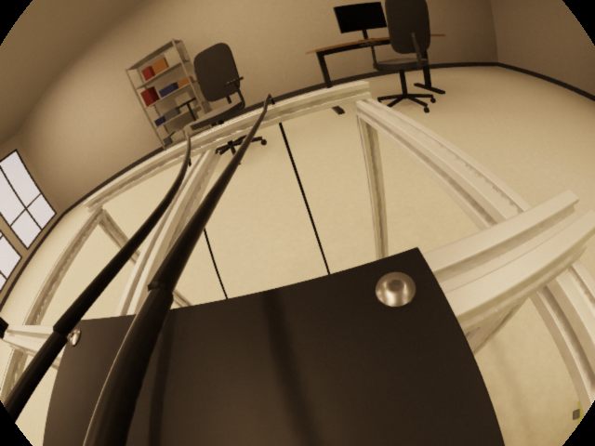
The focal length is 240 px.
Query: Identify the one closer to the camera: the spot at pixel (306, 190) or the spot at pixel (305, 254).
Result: the spot at pixel (305, 254)
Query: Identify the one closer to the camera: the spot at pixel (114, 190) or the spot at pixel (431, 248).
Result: the spot at pixel (114, 190)
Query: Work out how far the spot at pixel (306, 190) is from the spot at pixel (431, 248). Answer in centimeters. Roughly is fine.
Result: 78 cm
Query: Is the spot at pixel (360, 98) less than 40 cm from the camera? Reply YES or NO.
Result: YES
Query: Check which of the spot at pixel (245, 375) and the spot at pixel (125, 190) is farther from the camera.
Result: the spot at pixel (125, 190)
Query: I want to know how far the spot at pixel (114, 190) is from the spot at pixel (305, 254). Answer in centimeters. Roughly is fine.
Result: 79 cm
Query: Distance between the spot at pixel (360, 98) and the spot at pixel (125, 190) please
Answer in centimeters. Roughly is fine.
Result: 34 cm
